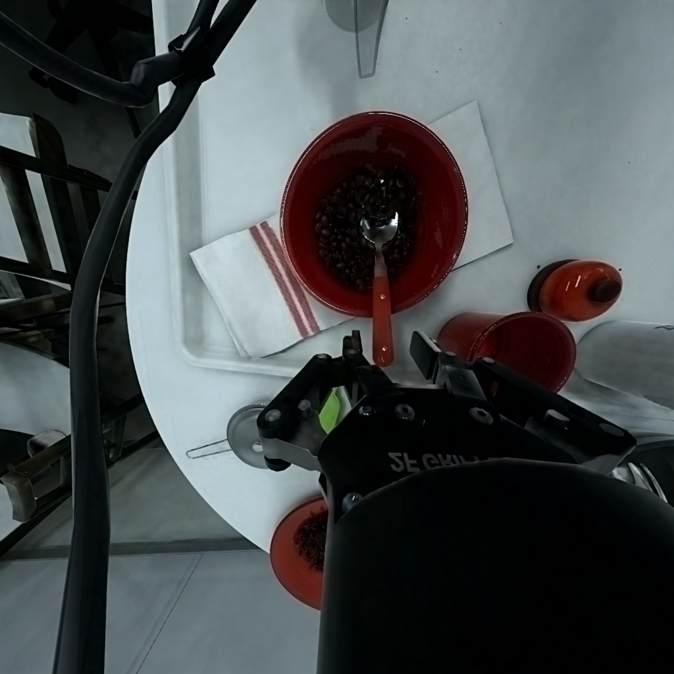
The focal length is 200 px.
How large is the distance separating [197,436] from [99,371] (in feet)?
4.546

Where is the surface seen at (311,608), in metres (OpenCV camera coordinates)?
(-0.059, 0.612, 0.442)

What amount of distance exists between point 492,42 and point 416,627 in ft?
1.264

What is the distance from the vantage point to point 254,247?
0.225 m

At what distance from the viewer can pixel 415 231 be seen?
0.217 metres

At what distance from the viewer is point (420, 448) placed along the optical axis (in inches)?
2.56

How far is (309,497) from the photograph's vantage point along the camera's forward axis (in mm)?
322

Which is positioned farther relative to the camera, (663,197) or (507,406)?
(663,197)

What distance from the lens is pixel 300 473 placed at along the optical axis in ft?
1.024

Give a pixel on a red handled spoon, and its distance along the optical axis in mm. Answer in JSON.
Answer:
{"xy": [385, 345], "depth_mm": 168}

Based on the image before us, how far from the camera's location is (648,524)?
0.026 m

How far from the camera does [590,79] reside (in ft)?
0.628

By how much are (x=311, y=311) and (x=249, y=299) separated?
0.245 ft

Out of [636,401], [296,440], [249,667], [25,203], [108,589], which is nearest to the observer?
[296,440]

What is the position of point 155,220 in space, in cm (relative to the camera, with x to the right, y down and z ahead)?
(-22.4, -14.3, 24.2)

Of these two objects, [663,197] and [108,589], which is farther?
[108,589]

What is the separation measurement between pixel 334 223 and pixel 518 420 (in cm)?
22.7

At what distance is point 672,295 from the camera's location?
0.228 meters
